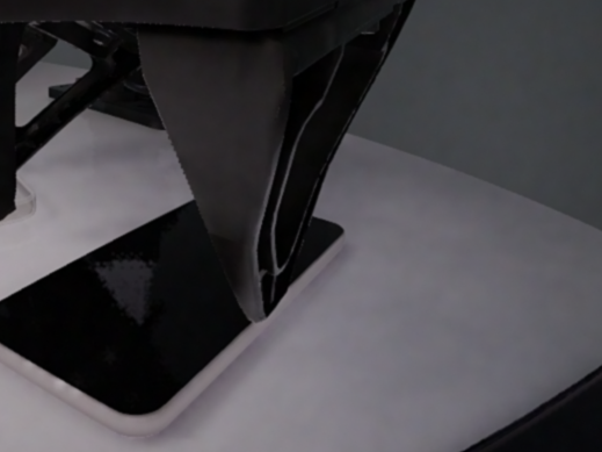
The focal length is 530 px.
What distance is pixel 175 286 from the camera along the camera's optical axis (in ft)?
0.547

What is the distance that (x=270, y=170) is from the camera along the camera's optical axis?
0.067 metres

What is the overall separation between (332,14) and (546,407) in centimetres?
12.2

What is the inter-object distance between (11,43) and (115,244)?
8.3cm

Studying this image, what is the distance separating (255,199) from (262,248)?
0.028 meters

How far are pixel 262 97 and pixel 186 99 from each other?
1.1 centimetres

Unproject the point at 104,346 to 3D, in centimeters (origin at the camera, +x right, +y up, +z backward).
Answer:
(-5.2, -3.2, -13.2)

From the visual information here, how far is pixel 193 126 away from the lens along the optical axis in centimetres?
6.5

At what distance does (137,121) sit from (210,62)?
0.368 m

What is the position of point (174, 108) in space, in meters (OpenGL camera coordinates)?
(-0.015, 0.015, -0.063)

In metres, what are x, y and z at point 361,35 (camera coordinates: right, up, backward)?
(0.012, 0.035, -0.093)

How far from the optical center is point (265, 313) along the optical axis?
11.8cm

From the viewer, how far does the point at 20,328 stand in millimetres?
132

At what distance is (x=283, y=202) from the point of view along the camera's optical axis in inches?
4.43

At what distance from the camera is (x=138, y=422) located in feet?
0.366

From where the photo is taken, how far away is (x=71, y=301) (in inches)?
5.87

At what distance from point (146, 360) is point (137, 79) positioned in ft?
1.156

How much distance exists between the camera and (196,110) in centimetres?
6.2
